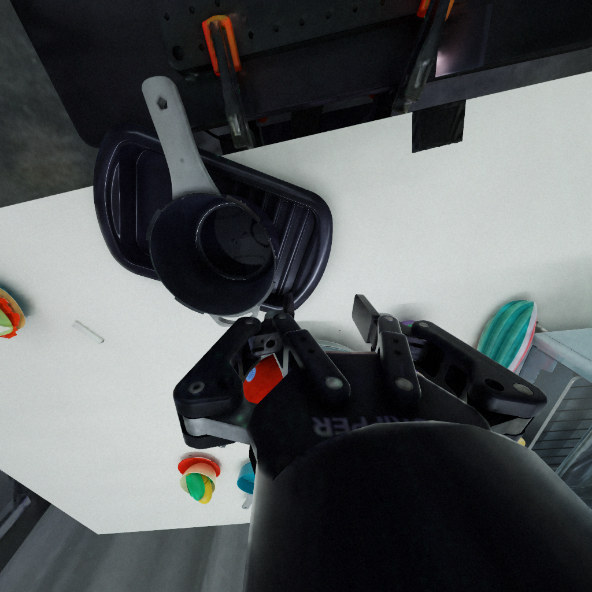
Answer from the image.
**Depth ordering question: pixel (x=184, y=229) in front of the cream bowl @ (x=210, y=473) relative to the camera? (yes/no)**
Yes

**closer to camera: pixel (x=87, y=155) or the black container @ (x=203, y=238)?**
black container @ (x=203, y=238)

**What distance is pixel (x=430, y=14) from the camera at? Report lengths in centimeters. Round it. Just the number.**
19

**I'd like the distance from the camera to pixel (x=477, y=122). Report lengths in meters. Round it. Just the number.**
0.22

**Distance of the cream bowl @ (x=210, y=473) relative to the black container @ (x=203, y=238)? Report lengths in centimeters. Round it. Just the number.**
52

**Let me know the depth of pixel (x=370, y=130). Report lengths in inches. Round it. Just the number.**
9

